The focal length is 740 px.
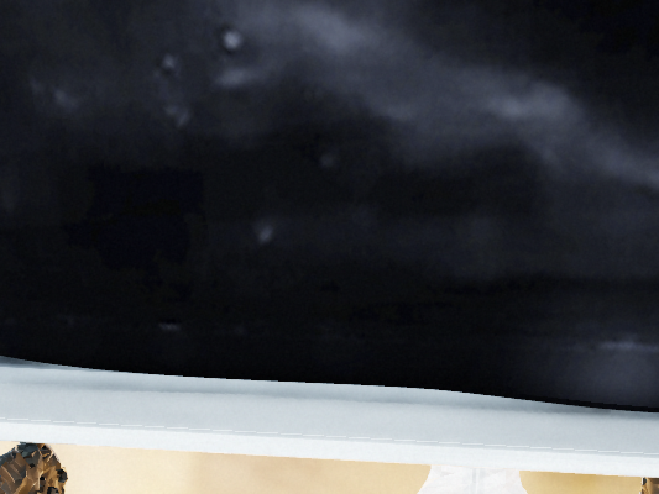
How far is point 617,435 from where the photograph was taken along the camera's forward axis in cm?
9.2

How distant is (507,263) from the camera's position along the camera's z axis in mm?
107

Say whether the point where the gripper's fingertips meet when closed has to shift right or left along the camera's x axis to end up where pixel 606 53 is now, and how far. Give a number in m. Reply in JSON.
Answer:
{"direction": "right", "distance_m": 0.033}

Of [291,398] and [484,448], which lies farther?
[291,398]

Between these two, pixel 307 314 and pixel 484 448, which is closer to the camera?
pixel 484 448

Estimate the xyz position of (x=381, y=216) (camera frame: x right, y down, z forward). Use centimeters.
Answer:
(0.8, -0.4, 10.8)

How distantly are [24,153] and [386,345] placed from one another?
2.48 inches

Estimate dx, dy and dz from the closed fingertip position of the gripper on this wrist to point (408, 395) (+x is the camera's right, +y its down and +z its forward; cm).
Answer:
(1.0, -0.9, 0.7)

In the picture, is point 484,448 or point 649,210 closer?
point 484,448

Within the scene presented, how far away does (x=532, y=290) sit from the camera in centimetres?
10.7

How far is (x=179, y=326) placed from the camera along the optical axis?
11.3 centimetres

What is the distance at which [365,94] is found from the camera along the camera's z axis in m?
0.104

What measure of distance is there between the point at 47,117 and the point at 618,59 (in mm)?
82

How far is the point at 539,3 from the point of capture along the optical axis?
0.098 m

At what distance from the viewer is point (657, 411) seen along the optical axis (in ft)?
0.369

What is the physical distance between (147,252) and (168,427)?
0.035 metres

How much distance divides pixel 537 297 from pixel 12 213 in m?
0.080

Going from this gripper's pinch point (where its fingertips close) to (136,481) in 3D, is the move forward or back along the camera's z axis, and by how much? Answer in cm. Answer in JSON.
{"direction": "forward", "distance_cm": 2.4}

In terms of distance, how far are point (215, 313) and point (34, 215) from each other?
32 mm

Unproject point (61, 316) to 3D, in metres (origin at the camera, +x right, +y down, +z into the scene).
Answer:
(-0.041, 0.011, 0.114)

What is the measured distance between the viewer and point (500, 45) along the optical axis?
9.9 centimetres

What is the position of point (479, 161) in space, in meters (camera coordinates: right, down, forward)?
(0.021, -0.012, 0.104)

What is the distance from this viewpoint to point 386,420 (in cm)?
9.6

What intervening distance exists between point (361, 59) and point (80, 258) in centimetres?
5.2

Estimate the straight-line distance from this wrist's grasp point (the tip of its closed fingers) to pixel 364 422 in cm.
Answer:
2.6
